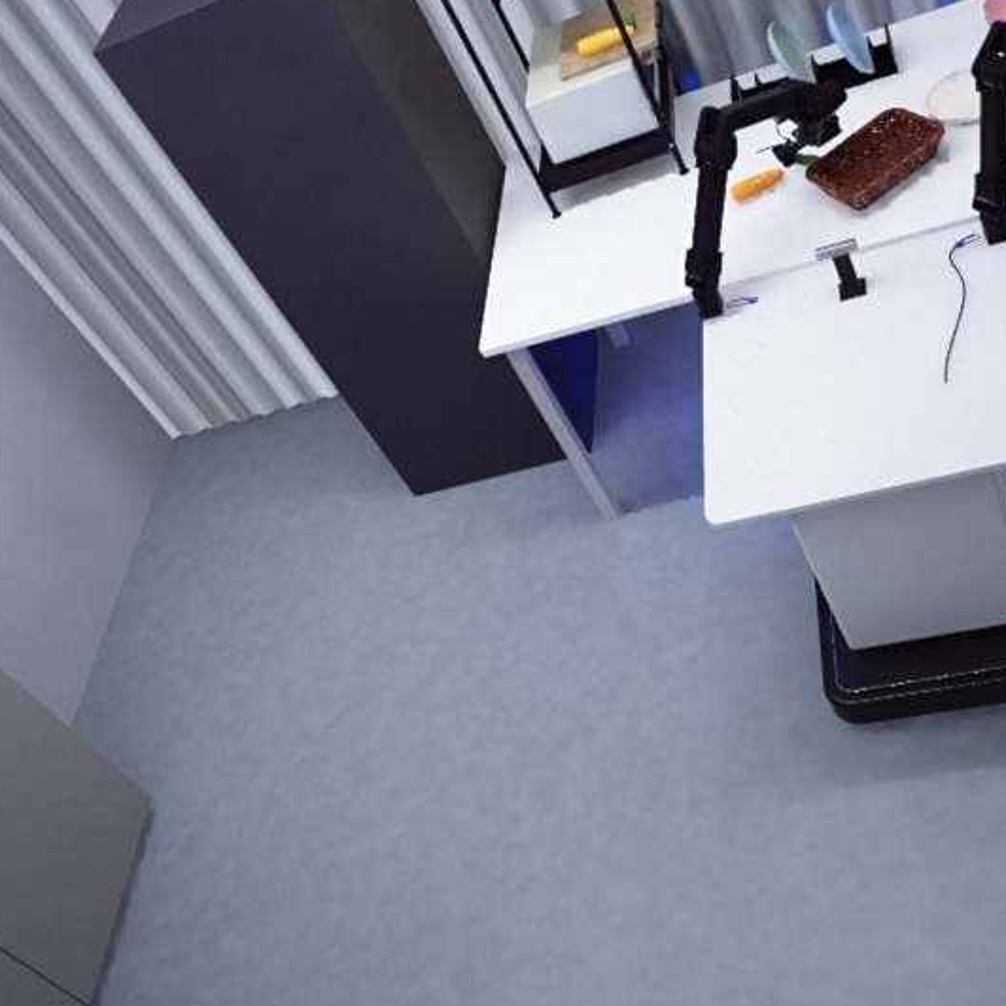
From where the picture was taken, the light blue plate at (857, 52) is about 3.5 meters away.
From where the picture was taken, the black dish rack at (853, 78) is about 3.5 meters away.
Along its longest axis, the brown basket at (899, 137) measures 0.3 meters.
